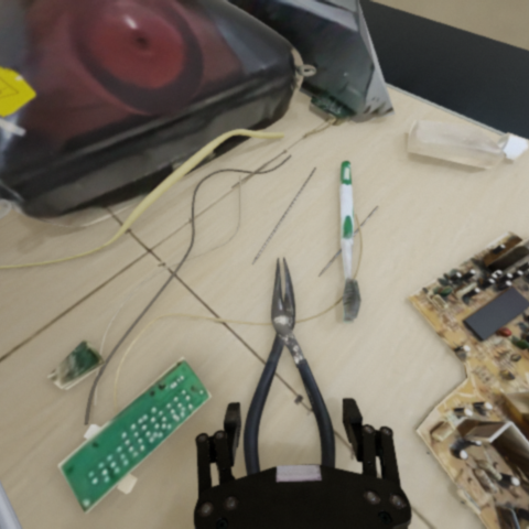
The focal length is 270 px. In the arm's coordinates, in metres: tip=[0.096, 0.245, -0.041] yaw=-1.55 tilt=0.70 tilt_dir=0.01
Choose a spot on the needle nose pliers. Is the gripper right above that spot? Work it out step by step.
Needle nose pliers: at (283, 336)
Going straight down, the gripper lands at: (290, 413)
Gap right in the picture ≈ -0.003 m
Gap up in the picture ≈ 0.054 m
Picture right, in the arm's axes = (cos(yaw), sin(yaw)) = (cos(-1.55), sin(-1.55)) = (0.021, -1.000)
Picture up, in the arm's axes = (-sin(yaw), cos(yaw)) = (1.000, 0.021)
Move = gap right · picture right + gap up · picture up = -0.003 · (0.021, -1.000) + 0.054 · (1.000, 0.021) = (0.054, 0.004) m
Goal = tip + move = (0.096, 0.245) + (0.054, 0.004) = (0.150, 0.249) m
Distance to move = √(0.054² + 0.004²) = 0.054 m
Lined up (within 0.02 m)? 0.054 ≥ 0.02, so no
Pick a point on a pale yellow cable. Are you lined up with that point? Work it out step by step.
Pale yellow cable: at (279, 135)
Going straight down, the gripper lands at: (290, 413)
Gap right in the picture ≈ 0.003 m
Gap up in the picture ≈ 0.309 m
Picture right, in the arm's axes = (cos(yaw), sin(yaw)) = (cos(-1.55), sin(-1.55)) = (0.021, -1.000)
Picture up, in the arm's axes = (-sin(yaw), cos(yaw)) = (1.000, 0.021)
Move = gap right · picture right + gap up · picture up = 0.003 · (0.021, -1.000) + 0.309 · (1.000, 0.021) = (0.309, 0.003) m
Goal = tip + move = (0.096, 0.245) + (0.309, 0.003) = (0.405, 0.248) m
Distance to move = √(0.309² + 0.003²) = 0.309 m
Lined up (within 0.02 m)? 0.309 ≥ 0.02, so no
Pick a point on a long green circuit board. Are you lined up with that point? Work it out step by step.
Long green circuit board: at (172, 399)
Going straight down, the gripper lands at: (290, 413)
Gap right in the picture ≈ -0.084 m
Gap up in the picture ≈ 0.012 m
Picture right, in the arm's axes = (cos(yaw), sin(yaw)) = (cos(-1.55), sin(-1.55)) = (0.021, -1.000)
Picture up, in the arm's axes = (-sin(yaw), cos(yaw)) = (1.000, 0.021)
Move = gap right · picture right + gap up · picture up = -0.084 · (0.021, -1.000) + 0.012 · (1.000, 0.021) = (0.010, 0.084) m
Goal = tip + move = (0.096, 0.245) + (0.010, 0.084) = (0.106, 0.329) m
Distance to move = √(0.010² + 0.084²) = 0.085 m
Lined up (within 0.02 m)? 0.085 ≥ 0.02, so no
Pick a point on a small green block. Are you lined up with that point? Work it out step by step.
Small green block: at (75, 365)
Going straight down, the gripper lands at: (290, 413)
Gap right in the picture ≈ -0.162 m
Gap up in the picture ≈ 0.038 m
Picture right, in the arm's axes = (cos(yaw), sin(yaw)) = (cos(-1.55), sin(-1.55)) = (0.021, -1.000)
Picture up, in the arm's axes = (-sin(yaw), cos(yaw)) = (1.000, 0.021)
Move = gap right · picture right + gap up · picture up = -0.162 · (0.021, -1.000) + 0.038 · (1.000, 0.021) = (0.035, 0.163) m
Goal = tip + move = (0.096, 0.245) + (0.035, 0.163) = (0.131, 0.408) m
Distance to move = √(0.035² + 0.163²) = 0.167 m
Lined up (within 0.02 m)? 0.167 ≥ 0.02, so no
